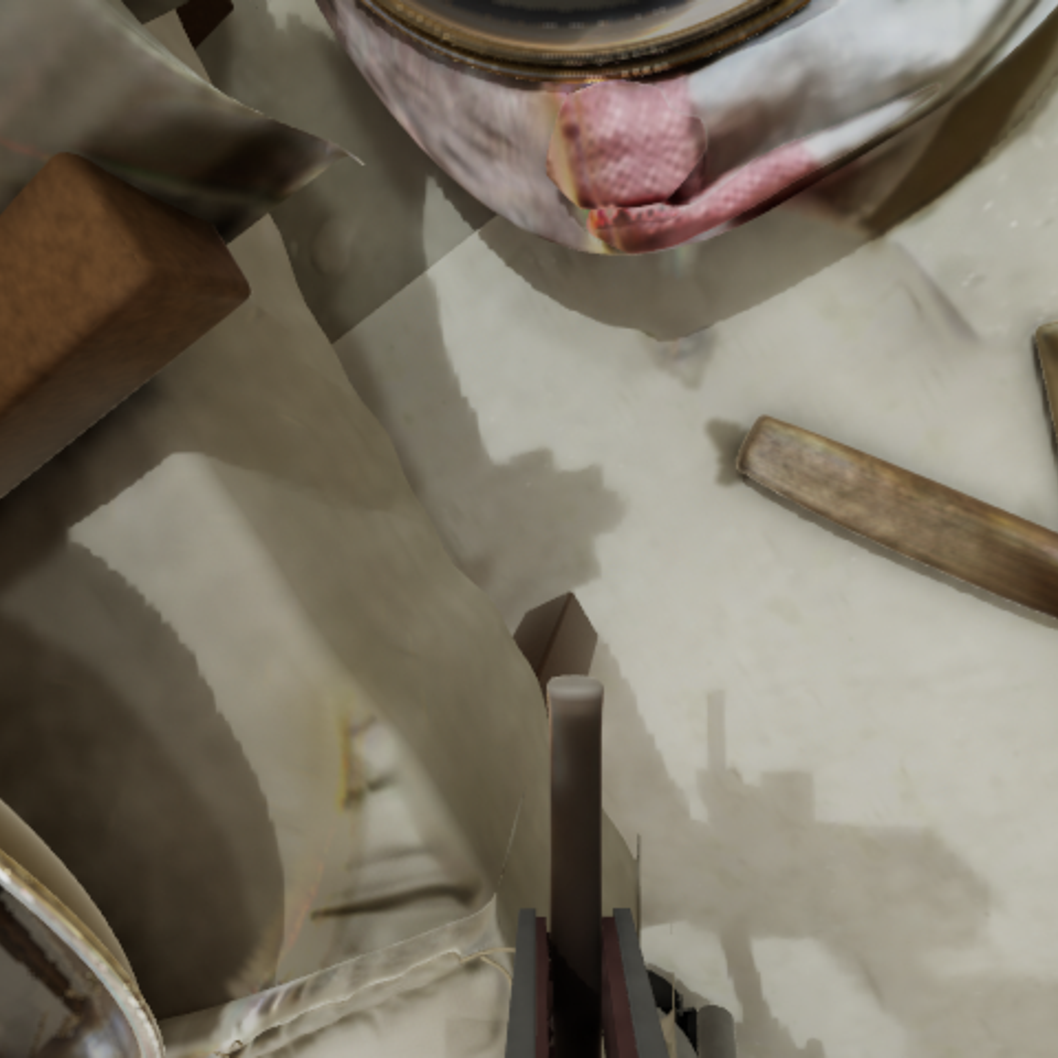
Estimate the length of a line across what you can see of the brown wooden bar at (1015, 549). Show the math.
Physical size ≈ 4.3 cm
Opposite edges: (997, 594), (1027, 520)
Size in pixels = sqrt((1027 - 997)^2 + (594 - 520)^2) = 80 px
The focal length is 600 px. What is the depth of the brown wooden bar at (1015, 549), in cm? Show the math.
Depth = focal length * physical size / size in pixels = 600 * 4.3 / 80 = 32.2 cm
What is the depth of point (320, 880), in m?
0.162
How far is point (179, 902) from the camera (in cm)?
17.6
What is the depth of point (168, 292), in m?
0.107
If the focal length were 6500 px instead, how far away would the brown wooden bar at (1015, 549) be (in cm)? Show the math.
Depth = focal length * physical size / size in pixels = 6500 * 4.3 / 80 = 349.4 cm
